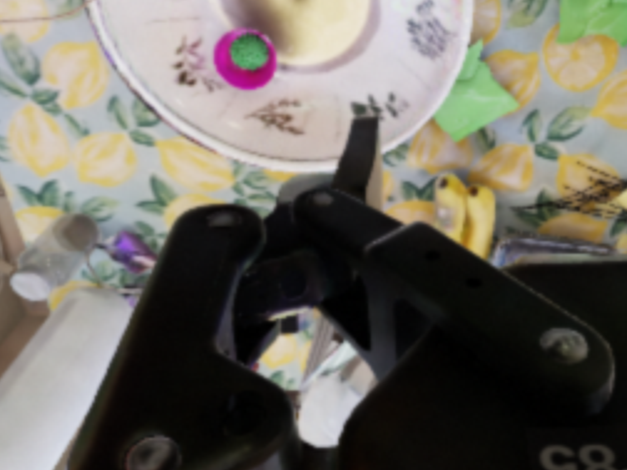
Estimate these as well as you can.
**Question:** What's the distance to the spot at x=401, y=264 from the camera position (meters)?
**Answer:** 0.091

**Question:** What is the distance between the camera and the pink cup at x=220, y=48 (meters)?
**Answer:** 0.584

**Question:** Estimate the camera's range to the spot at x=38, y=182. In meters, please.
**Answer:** 0.788

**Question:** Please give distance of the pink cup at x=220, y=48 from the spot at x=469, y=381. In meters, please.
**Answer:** 0.552

